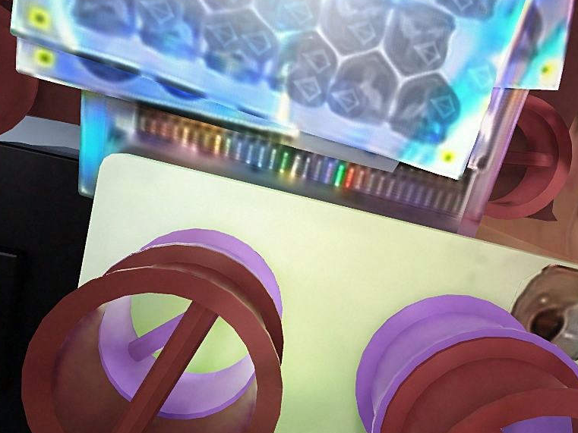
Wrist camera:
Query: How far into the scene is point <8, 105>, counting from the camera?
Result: Roughly 17 in.
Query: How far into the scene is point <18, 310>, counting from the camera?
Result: Roughly 32 in.
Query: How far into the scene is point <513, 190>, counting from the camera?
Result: Roughly 20 in.
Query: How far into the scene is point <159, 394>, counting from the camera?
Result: Roughly 9 in.
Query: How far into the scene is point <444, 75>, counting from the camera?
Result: Roughly 13 in.
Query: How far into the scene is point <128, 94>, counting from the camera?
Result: Roughly 13 in.
